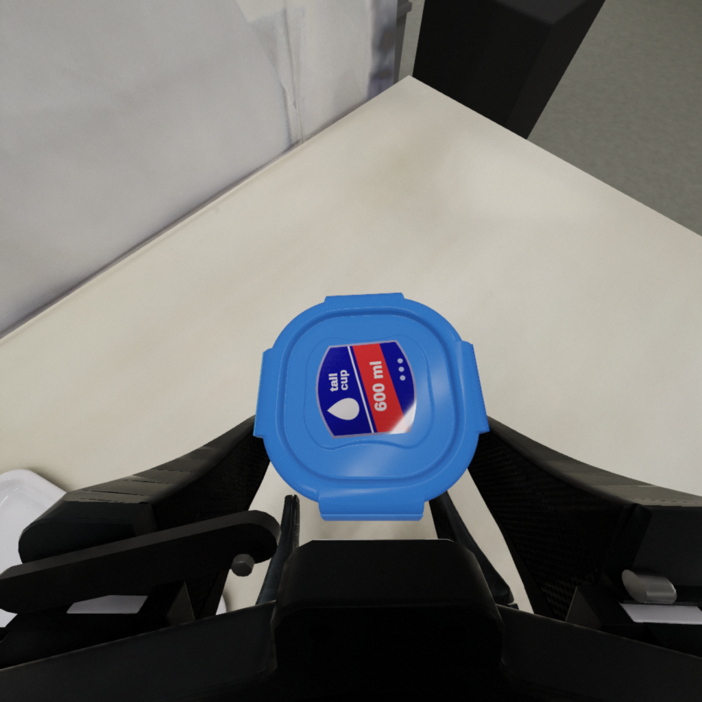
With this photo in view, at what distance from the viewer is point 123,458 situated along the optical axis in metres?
0.27

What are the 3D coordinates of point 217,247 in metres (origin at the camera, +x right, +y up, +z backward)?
(-0.173, 0.135, -0.359)

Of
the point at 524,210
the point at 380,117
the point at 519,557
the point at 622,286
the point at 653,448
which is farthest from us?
the point at 380,117

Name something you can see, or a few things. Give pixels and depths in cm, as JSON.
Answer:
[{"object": "blue lid", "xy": [376, 449], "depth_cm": 9.8}]

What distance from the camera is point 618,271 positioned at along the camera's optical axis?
349 mm

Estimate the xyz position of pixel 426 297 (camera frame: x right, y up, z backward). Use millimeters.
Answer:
(91, 64, -334)

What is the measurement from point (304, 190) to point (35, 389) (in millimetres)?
393

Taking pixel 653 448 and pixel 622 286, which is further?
pixel 622 286

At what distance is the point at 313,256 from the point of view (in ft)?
1.16

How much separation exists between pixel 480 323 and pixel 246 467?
30.1 centimetres

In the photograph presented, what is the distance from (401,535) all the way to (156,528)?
0.25 meters

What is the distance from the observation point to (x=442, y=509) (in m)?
0.19

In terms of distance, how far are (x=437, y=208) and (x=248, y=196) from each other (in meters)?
0.26

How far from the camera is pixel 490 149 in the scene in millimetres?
424

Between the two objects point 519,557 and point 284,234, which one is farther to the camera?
point 284,234

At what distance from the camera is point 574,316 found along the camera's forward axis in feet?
1.07

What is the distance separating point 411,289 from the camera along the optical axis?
0.34 metres

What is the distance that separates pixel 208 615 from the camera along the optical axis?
7.4cm
